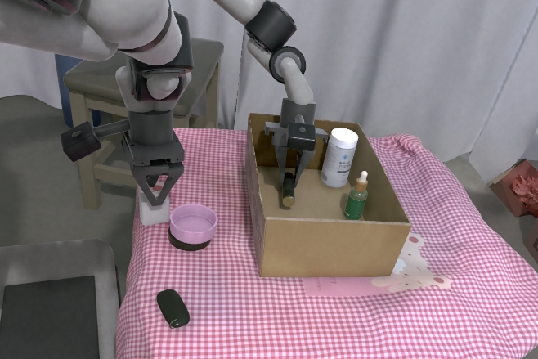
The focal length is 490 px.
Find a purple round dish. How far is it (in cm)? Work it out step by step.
Position in the image: (186, 222)
Endpoints: (170, 223), (217, 223)
Apparent size = 217 - 170 = 47 px
Physical size ≈ 6.6 cm
Depth = focal length × physical size / apparent size = 490 × 6.6 / 47 = 68.8 cm
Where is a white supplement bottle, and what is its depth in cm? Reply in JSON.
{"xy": [338, 175], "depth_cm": 88.4}
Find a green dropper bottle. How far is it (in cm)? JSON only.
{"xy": [351, 210], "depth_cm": 81.8}
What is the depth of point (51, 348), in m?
0.796
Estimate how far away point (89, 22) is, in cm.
29.6
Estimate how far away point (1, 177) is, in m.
1.409
